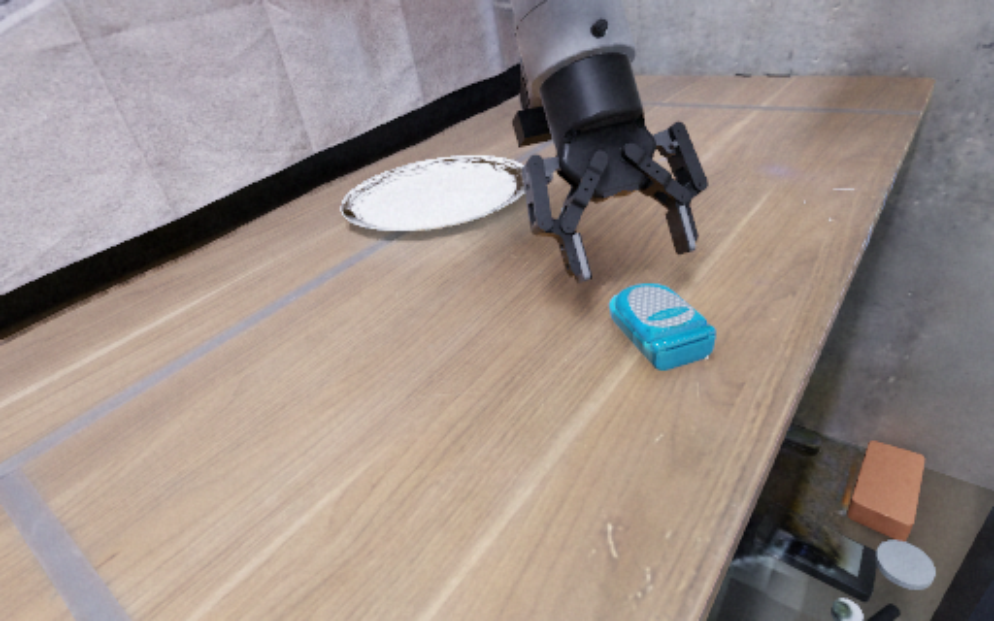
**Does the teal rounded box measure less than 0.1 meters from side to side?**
Yes.

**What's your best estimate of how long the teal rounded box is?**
0.081 meters.

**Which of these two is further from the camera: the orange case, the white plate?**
The orange case.

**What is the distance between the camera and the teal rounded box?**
0.432 meters.

